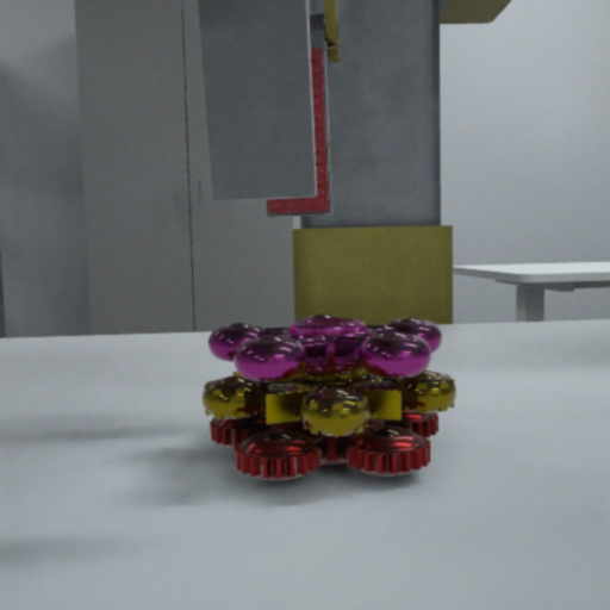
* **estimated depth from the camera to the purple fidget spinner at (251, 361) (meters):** 0.17
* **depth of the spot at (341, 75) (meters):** 0.57
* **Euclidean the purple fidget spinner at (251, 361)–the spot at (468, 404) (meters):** 0.13
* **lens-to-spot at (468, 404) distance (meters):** 0.27
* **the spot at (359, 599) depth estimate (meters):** 0.12
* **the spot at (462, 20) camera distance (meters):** 0.71
